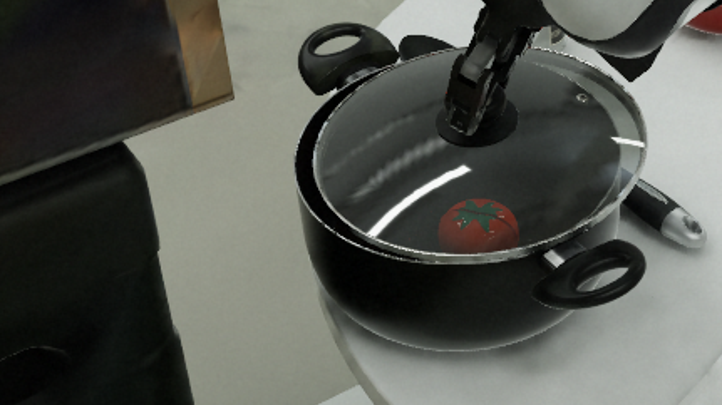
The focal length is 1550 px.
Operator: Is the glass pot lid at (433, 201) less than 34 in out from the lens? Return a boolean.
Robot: false
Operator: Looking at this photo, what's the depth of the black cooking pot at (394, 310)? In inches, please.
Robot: 43.7
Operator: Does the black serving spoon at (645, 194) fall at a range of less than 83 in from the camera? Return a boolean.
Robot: true
